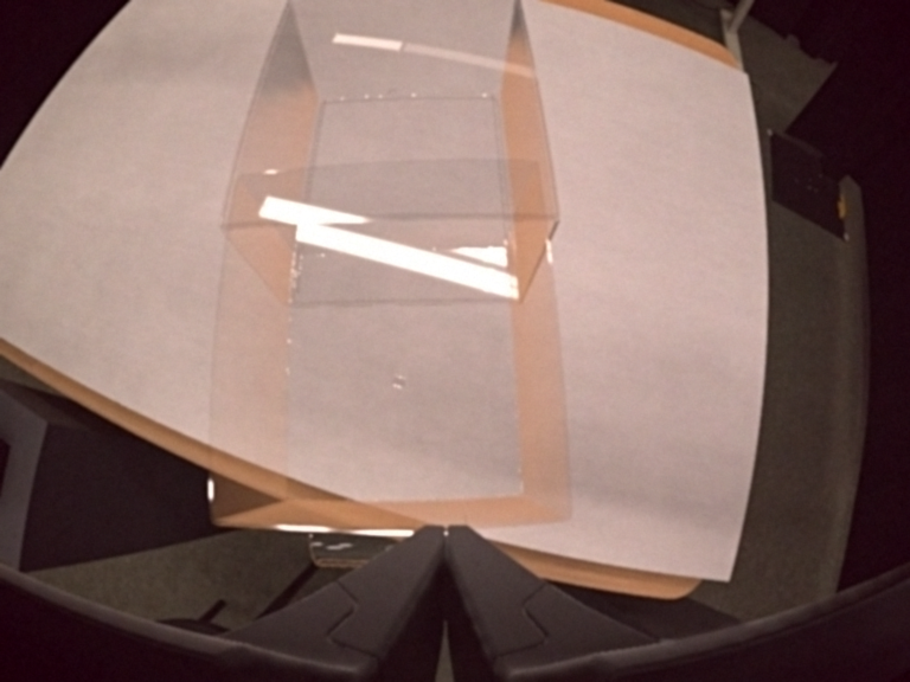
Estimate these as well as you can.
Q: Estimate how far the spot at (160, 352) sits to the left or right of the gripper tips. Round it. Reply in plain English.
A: It comes to 21cm to the left.
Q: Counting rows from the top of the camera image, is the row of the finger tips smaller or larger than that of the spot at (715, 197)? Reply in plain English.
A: The row number is larger for the finger tips.
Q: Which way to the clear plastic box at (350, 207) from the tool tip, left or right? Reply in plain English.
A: I'd say left.
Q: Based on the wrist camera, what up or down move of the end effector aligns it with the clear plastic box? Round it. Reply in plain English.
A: 9cm up.
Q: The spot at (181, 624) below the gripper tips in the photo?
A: Yes.
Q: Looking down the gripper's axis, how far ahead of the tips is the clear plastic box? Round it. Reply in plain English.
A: Around 12cm to go.
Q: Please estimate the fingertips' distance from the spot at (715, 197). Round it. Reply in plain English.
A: 37cm, roughly.
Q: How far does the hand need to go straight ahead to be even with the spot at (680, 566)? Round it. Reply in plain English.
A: Around 17cm forward.
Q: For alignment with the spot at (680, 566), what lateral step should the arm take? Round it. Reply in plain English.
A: Roughly 15cm to the right.
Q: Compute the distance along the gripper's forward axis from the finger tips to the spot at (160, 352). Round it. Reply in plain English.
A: Something like 20cm.
